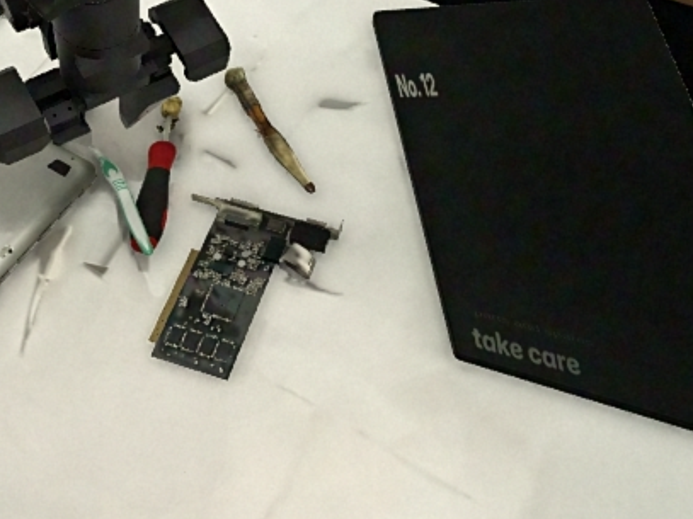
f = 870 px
Input: Hey, which is nearer the camera, point (53,65) or point (101,269)?
Output: point (101,269)
Input: How far away does the flat black box at (583,128) sit from the point where this was shot?
Output: 821 mm
Input: Quick one: point (240,84) nearer the lens than point (41,434)? (yes/no)
Output: no
Input: Can you tell how far the black graphics card at (235,235) is from the camera?
Output: 734 mm
Input: Give an estimate of the distance between the flat black box at (583,128) and point (101,269).
Output: 441 mm
